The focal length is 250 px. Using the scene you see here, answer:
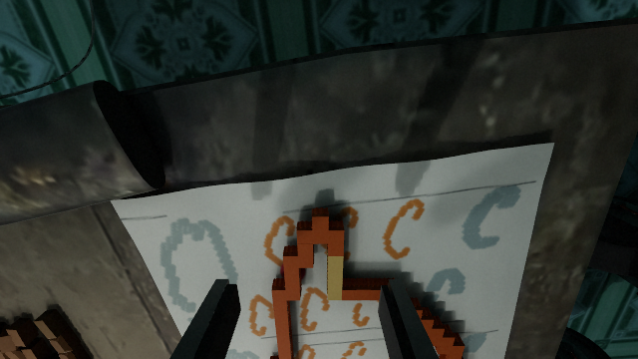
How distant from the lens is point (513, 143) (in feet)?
0.296

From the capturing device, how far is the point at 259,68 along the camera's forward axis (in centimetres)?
8.2

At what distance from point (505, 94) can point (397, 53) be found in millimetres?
40

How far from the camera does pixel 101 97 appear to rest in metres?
0.074

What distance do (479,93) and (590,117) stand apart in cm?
4.2

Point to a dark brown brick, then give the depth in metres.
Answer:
(54,319), 0.123 metres

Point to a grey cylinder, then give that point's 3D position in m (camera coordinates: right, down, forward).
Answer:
[101,165], at (-0.070, -0.005, 0.079)

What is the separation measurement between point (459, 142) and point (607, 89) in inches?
1.94

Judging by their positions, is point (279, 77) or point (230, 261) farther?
point (230, 261)

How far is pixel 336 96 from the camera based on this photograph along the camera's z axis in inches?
3.31

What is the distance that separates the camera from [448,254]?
0.107 m

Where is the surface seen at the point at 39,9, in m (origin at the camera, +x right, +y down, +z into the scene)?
(-0.391, -0.238, 0.344)

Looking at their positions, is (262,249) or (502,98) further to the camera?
(262,249)

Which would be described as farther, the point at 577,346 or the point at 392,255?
the point at 577,346

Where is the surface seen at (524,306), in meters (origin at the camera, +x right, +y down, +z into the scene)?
(0.102, 0.063, 0.122)

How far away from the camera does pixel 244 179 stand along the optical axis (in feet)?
0.316

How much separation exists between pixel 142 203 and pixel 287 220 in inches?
2.23

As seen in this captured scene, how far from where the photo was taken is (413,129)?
0.088 m

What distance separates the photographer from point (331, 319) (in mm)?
123
